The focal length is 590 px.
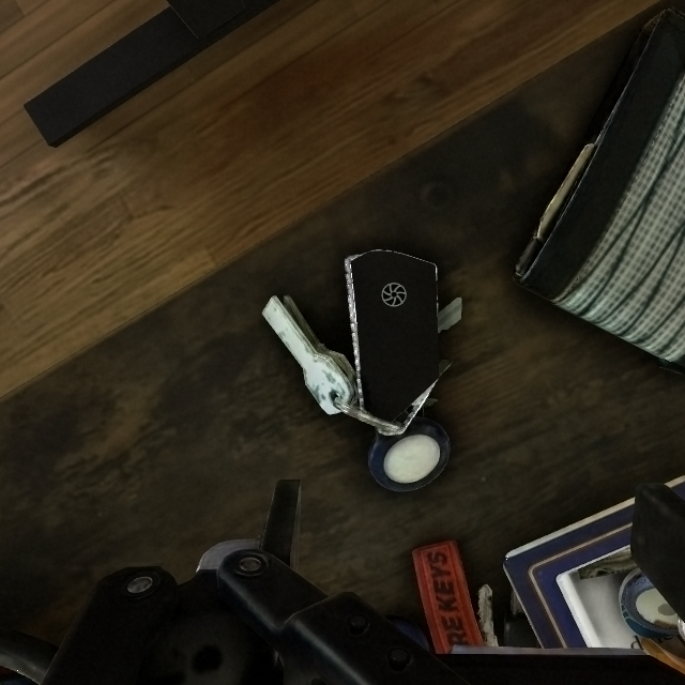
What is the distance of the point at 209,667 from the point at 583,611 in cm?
22.5

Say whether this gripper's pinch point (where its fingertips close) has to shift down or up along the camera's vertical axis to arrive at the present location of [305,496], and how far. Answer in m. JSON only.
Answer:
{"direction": "down", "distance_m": 0.030}

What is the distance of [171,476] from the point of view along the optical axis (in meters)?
0.28

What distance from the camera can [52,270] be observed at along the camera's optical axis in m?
1.03

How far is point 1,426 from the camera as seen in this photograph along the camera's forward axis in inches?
10.94

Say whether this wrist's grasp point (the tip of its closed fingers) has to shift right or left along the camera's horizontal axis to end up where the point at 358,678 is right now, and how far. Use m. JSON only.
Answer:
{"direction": "left", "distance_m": 0.031}

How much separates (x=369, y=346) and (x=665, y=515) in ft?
0.42

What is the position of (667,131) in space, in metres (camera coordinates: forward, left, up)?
(0.219, -0.120, 0.078)

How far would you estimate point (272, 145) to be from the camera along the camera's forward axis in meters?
0.98

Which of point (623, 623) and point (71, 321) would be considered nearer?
point (623, 623)

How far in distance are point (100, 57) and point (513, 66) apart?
2.105ft

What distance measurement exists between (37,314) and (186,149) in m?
0.39

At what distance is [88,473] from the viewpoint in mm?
280

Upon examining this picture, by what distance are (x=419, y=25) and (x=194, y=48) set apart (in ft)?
1.16

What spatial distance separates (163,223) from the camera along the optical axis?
100.9cm

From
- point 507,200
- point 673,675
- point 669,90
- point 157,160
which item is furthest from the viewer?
point 157,160

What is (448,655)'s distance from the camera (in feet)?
0.30

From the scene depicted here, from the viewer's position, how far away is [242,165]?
988 millimetres

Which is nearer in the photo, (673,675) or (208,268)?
(673,675)

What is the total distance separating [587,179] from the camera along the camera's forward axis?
0.713ft

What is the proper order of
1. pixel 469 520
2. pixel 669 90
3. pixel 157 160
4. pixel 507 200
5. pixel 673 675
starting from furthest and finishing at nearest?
1. pixel 157 160
2. pixel 469 520
3. pixel 507 200
4. pixel 669 90
5. pixel 673 675

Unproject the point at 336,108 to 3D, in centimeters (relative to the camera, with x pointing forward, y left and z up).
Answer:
(96.7, 1.0, 38.1)

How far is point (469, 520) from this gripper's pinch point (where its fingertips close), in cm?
12.0

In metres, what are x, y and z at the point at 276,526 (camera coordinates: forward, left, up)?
(0.127, 0.014, -0.039)

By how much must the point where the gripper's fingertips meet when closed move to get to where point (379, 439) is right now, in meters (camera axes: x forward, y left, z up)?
(0.084, 0.018, 0.001)

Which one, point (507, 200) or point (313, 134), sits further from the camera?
point (313, 134)

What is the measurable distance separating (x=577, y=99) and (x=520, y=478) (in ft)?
0.55
